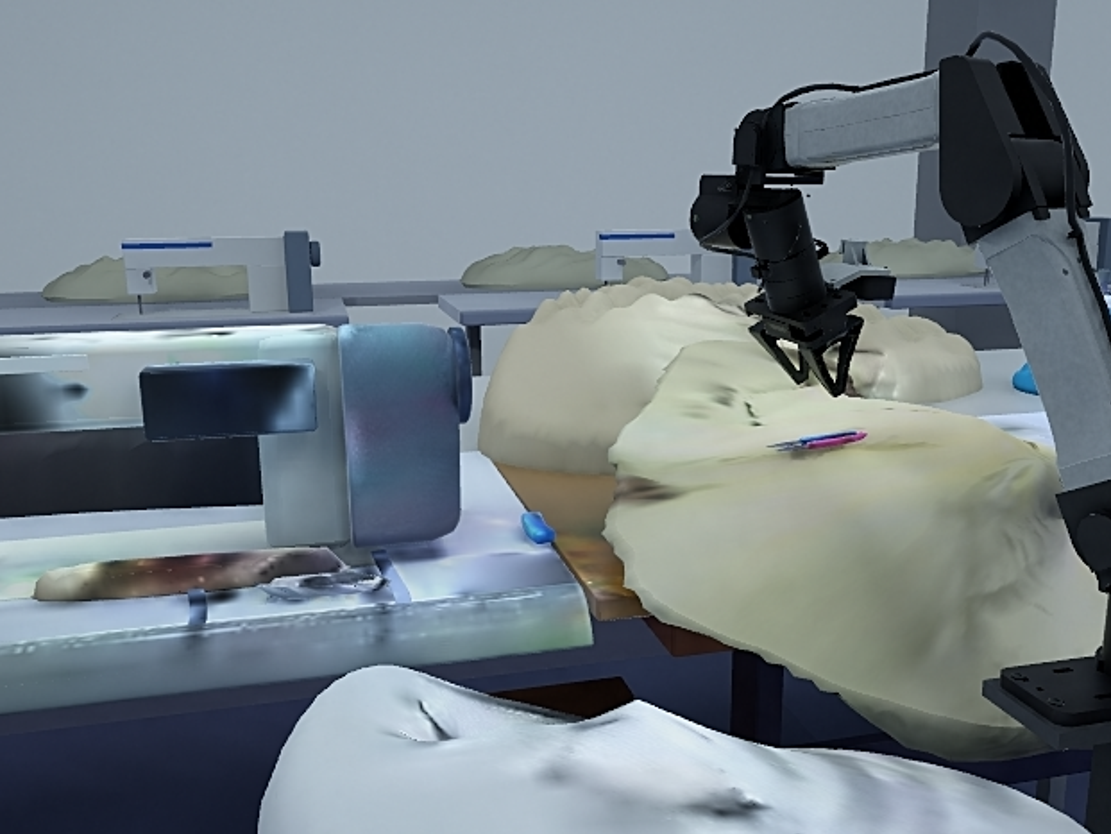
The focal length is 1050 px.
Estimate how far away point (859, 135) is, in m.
0.87
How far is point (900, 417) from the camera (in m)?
1.14
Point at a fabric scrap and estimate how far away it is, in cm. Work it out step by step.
Position in the image: (308, 561)
Endpoints: (35, 586), (343, 562)
Size in the image = sqrt((343 - 35)^2 + (586 - 562)^2) = 309 px
Physical size: about 26.2 cm
Distance from the camera = focal length * physical size / size in the image = 1050 * 26.2 / 309 = 89.0 cm
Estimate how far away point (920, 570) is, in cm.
93.6
